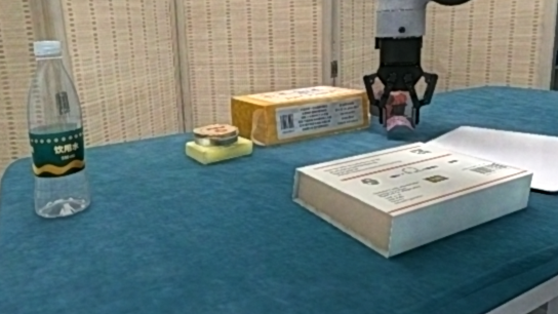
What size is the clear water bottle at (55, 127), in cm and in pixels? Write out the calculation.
True size ~ 18.8 cm
Edge pixels: (49, 55), (64, 216)
Size in the image = sqrt((64 - 49)**2 + (216 - 55)**2) = 162 px
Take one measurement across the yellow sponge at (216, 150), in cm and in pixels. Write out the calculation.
True size ~ 11.3 cm
Edge pixels: (186, 154), (252, 147)
Size in the image = sqrt((252 - 186)**2 + (154 - 147)**2) = 66 px
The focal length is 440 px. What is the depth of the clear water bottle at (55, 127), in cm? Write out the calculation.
Depth = focal length * true size / size in the image = 440 * 18.8 / 162 = 51.1 cm
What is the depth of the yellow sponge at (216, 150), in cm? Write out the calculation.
Depth = focal length * true size / size in the image = 440 * 11.3 / 66 = 75.3 cm
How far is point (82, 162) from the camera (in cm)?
53.4
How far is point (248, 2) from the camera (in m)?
1.359
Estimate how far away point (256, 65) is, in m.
1.395
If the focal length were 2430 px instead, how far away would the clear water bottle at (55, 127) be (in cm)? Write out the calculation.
Depth = focal length * true size / size in the image = 2430 * 18.8 / 162 = 282.0 cm
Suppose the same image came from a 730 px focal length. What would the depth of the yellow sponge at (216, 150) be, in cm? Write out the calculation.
Depth = focal length * true size / size in the image = 730 * 11.3 / 66 = 125.0 cm
